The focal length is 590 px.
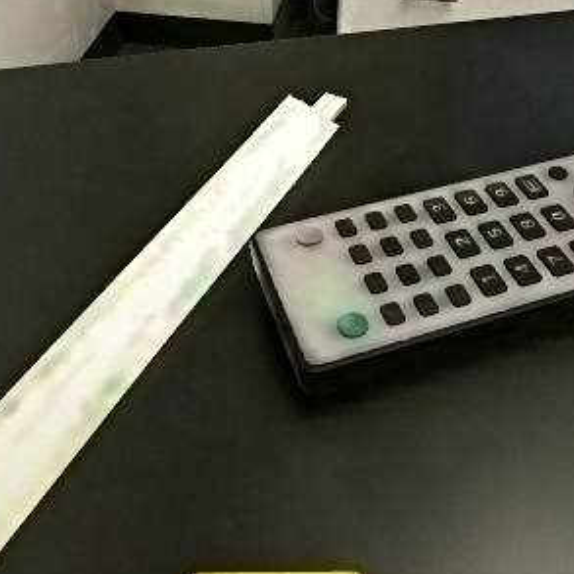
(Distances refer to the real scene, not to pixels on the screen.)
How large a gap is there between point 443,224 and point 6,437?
12.1 centimetres

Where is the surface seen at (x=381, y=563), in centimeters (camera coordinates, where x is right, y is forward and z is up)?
(2.0, 12.2, -6.0)

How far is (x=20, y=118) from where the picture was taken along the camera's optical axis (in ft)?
0.78

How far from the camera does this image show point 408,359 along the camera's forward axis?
140mm

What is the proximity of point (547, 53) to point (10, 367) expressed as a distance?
0.24 metres

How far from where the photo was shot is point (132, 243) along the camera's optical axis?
189 mm

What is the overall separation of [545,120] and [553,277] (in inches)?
4.11

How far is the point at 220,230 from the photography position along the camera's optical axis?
185 mm

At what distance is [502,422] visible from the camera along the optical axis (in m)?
0.14

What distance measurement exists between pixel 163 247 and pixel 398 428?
8.6 centimetres

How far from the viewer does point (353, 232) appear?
15.7cm

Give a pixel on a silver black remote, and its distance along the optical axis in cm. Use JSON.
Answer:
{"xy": [365, 265], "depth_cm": 15.1}

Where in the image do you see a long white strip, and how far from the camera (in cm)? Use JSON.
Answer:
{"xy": [130, 316], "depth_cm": 16.3}

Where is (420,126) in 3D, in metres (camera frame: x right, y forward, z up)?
(0.051, 0.225, 0.060)

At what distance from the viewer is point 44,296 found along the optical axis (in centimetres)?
17.6

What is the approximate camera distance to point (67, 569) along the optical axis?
0.12 m
